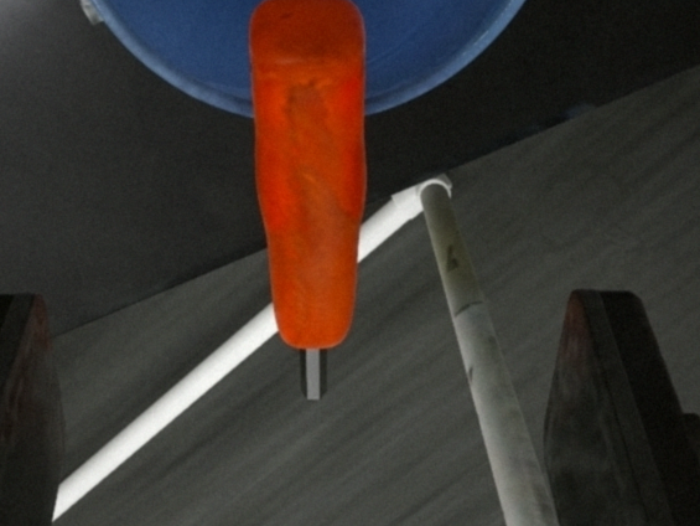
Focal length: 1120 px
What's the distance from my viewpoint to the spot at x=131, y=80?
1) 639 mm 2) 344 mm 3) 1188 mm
2
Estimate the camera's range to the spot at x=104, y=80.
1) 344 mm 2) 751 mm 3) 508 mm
1
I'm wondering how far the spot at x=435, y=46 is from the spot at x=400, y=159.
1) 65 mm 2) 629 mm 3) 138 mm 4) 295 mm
3
